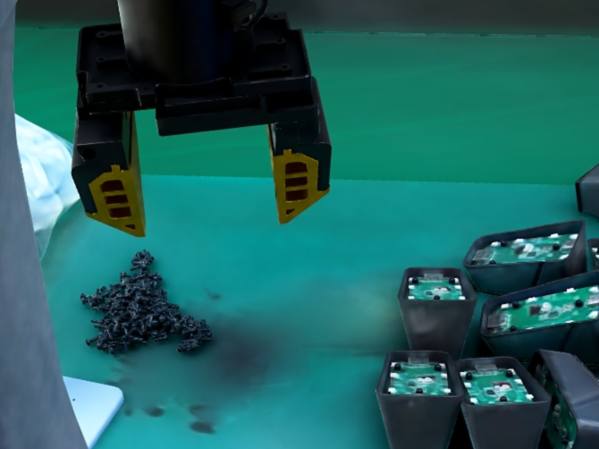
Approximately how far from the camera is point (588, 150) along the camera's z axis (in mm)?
860

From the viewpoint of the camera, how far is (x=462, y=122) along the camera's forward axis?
0.898m

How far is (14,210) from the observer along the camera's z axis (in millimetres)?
292

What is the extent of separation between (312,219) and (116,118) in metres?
0.259

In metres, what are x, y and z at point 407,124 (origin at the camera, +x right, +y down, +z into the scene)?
(0.079, -0.073, 0.898)

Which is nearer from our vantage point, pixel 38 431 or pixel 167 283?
pixel 38 431

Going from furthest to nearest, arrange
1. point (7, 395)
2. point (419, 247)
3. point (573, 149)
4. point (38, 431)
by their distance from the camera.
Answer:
point (573, 149) > point (419, 247) > point (38, 431) > point (7, 395)

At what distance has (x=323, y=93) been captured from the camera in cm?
94.0

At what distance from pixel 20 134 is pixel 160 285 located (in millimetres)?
141

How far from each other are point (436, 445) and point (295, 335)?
125 millimetres

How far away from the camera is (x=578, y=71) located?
3.126 ft

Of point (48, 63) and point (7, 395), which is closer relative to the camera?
point (7, 395)

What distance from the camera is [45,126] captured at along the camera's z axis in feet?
3.004

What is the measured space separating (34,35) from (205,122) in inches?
22.01

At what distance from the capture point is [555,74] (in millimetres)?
950

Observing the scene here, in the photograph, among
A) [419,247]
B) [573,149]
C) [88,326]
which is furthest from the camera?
[573,149]

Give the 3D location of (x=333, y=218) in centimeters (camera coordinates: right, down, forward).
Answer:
(2.2, -0.4, 78.7)

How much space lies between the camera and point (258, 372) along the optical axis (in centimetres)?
67.1

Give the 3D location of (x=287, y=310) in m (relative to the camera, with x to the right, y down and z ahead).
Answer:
(-0.007, 0.050, 0.713)

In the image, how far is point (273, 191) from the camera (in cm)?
81.4

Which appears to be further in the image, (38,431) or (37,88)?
(37,88)

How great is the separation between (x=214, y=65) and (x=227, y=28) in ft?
0.061

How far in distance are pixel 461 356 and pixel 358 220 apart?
14.2 cm
